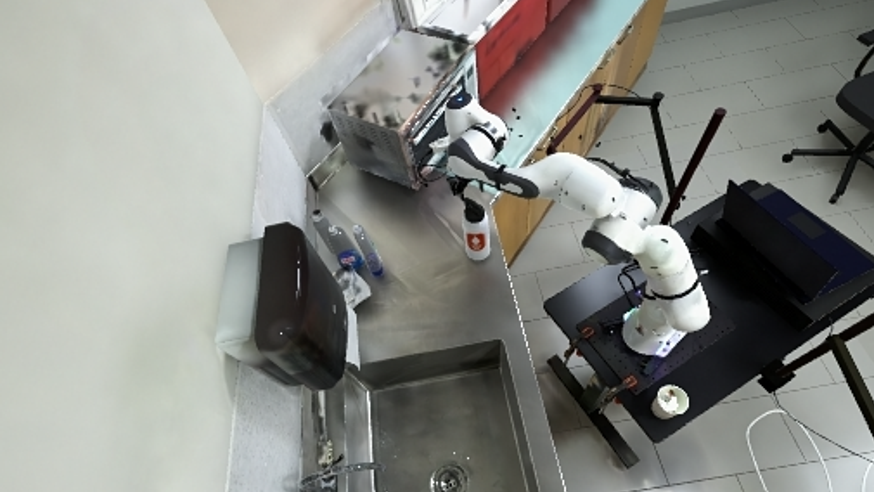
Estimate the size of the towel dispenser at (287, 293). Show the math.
Actual span ≈ 43.3 cm
Edge pixels: (276, 382), (297, 226)
Span in pixels = sqrt((297 - 276)^2 + (382 - 226)^2) = 157 px
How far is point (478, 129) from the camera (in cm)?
108.1
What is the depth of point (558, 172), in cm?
98.4
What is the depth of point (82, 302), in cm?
66.2
